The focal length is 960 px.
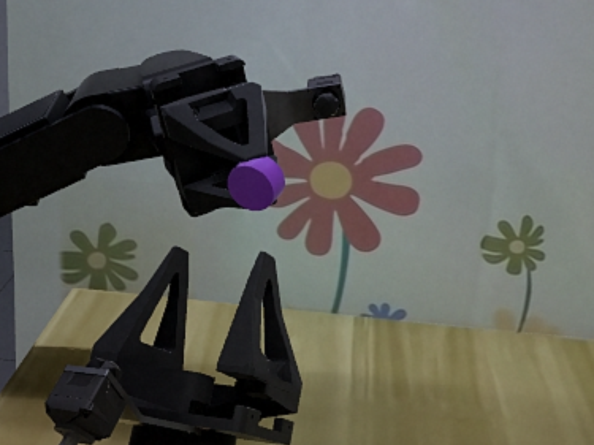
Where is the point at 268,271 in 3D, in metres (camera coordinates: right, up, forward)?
(-0.016, -0.028, 0.548)

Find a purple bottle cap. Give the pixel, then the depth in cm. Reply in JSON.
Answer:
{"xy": [252, 195], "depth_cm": 59.0}

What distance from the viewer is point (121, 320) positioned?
0.549 m

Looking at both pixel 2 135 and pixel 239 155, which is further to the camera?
pixel 2 135

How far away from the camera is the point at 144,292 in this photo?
1.828 ft

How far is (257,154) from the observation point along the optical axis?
0.588m

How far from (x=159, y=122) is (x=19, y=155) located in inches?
4.48

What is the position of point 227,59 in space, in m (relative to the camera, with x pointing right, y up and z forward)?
(-0.047, 0.111, 0.658)

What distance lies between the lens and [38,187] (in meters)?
0.740

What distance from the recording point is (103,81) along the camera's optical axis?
740 mm

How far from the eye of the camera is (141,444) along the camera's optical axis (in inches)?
20.37

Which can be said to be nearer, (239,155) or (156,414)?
(156,414)

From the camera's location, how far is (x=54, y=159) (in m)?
0.729

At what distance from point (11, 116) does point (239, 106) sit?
0.226 m

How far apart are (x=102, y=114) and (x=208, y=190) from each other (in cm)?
12.6

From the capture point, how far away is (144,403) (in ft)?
1.702

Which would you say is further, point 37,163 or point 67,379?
point 37,163

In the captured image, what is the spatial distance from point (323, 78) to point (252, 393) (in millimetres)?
271
